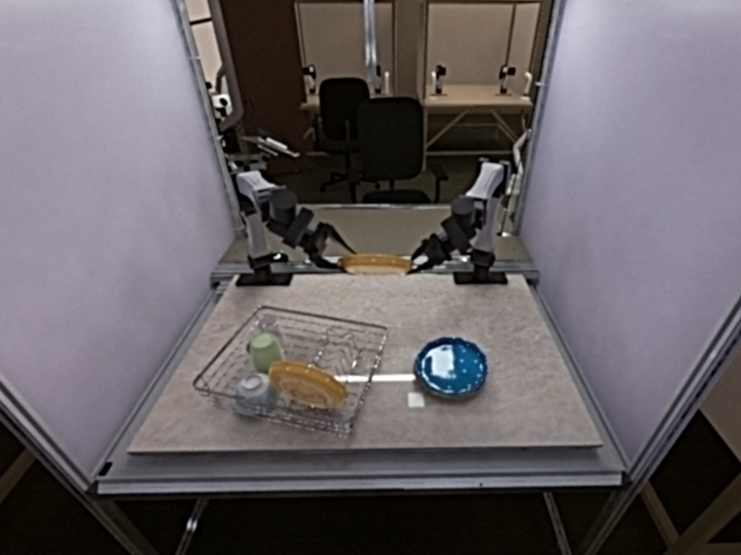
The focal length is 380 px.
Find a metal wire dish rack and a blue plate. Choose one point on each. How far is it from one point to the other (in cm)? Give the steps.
Metal wire dish rack: pixel (384, 327), depth ≈ 105.3 cm
Blue plate: pixel (454, 362), depth ≈ 105.7 cm
Difference in the image plane ≈ 21.9 cm
Depth difference = 105.7 - 105.3 = 0.4 cm
Straight-line distance = √(difference in the image plane² + depth difference²) = √(21.9² + 0.4²) = 21.9 cm
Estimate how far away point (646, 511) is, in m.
1.472
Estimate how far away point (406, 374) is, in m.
1.057
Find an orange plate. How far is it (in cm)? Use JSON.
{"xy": [357, 265], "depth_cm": 89.4}
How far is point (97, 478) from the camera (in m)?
0.862
